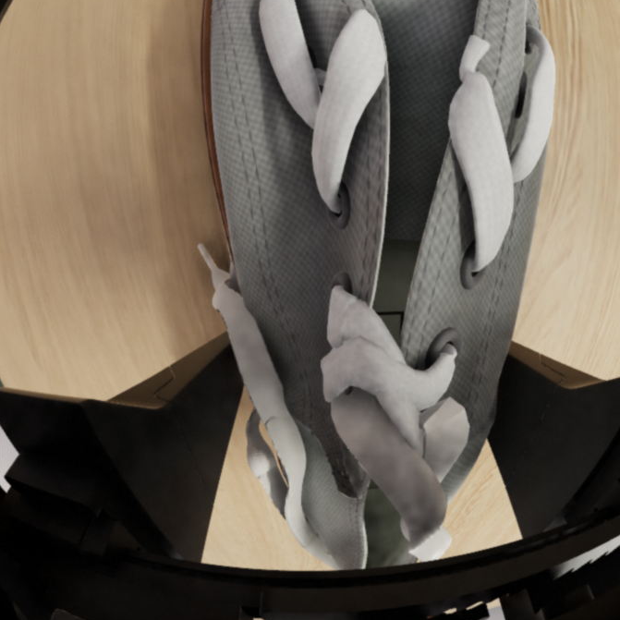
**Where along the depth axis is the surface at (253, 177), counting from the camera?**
6.5 centimetres.

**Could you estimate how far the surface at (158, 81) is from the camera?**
10.0 centimetres.

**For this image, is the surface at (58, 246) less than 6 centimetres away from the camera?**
No.

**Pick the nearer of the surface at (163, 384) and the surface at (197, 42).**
The surface at (163, 384).

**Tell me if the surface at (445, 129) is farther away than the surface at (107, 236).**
No.

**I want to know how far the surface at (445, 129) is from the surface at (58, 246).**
17.4 centimetres.

